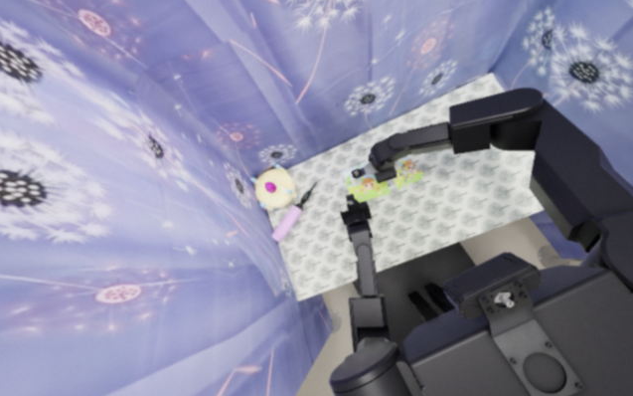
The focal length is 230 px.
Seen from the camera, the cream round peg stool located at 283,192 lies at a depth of 915 mm.
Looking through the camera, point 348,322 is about 1484 mm away.
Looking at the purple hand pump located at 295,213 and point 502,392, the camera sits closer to point 502,392.
